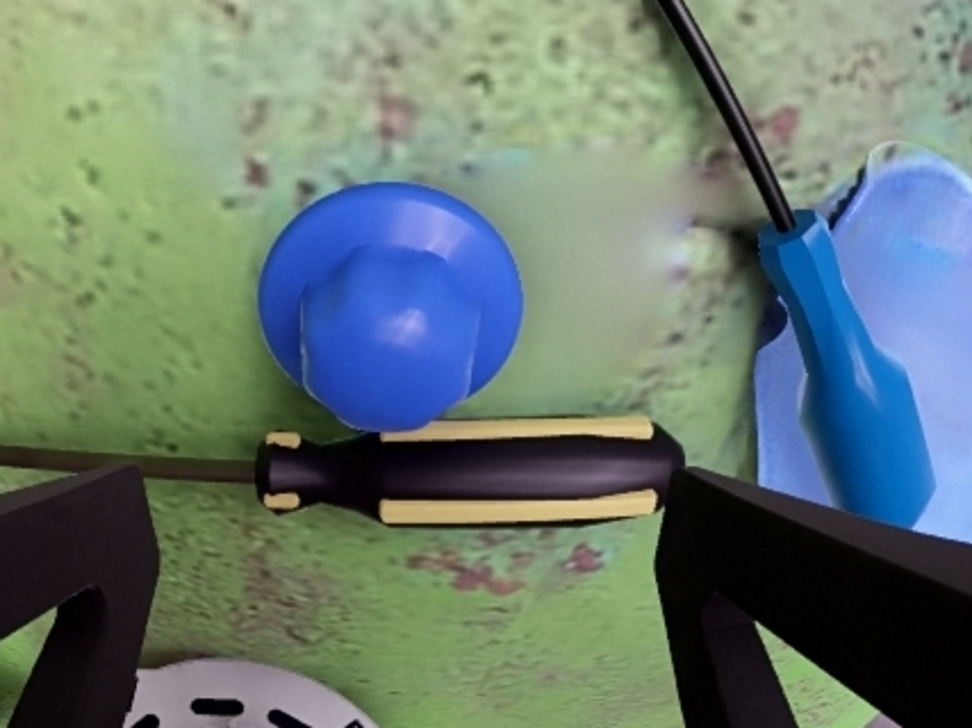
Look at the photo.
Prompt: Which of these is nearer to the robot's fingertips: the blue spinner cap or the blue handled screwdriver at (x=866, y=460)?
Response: the blue spinner cap

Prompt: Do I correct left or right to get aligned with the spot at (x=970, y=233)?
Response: right

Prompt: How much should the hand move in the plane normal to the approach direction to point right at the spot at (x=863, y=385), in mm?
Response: 96 millimeters right; 12 millimeters down

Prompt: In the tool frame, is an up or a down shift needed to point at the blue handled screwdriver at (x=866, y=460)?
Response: down

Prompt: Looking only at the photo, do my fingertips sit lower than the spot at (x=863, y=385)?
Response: yes

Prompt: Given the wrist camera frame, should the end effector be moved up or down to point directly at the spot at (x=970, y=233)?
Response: up

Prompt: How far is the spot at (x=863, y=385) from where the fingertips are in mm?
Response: 111 millimeters

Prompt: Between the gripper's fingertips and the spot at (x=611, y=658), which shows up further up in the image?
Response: the gripper's fingertips

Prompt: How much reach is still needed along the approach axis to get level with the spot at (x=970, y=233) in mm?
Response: 76 millimeters

